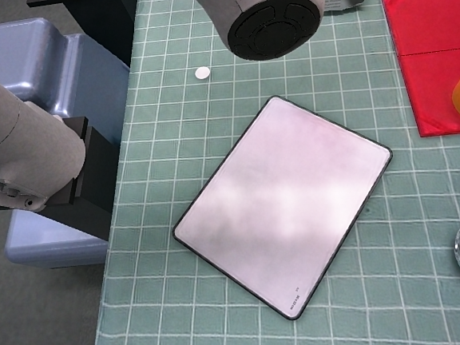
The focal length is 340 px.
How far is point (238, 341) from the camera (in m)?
0.460
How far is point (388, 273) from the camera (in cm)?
46.6
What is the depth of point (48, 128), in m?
0.538
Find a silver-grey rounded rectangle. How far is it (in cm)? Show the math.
Pixel: (291, 176)
Edges: (232, 280), (326, 117)
Apparent size = sqrt((326 - 232)^2 + (280 - 117)^2) = 188 px
True size ≈ 30.1 cm
Distance from the camera = focal length * true size / apparent size = 340 * 30.1 / 188 = 54.4 cm
